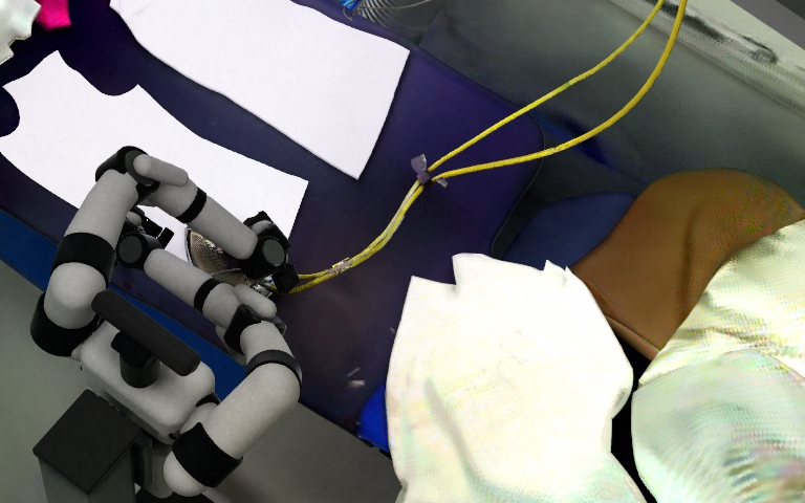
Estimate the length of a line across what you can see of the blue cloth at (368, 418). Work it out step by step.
Physical span ≈ 5.7 cm
Edges: (356, 420), (387, 416)
Span in pixels = √((387 − 356)² + (420 − 416)²) = 31 px
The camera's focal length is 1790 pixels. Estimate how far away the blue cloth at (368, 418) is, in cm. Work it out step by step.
Depth = focal length × physical span ÷ span in pixels = 1790 × 5.7 ÷ 31 = 329.1 cm
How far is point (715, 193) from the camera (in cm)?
340.1
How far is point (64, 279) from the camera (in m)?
2.633
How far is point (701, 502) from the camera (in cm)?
317.1
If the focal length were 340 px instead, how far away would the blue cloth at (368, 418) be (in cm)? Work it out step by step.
Depth = focal length × physical span ÷ span in pixels = 340 × 5.7 ÷ 31 = 62.5 cm
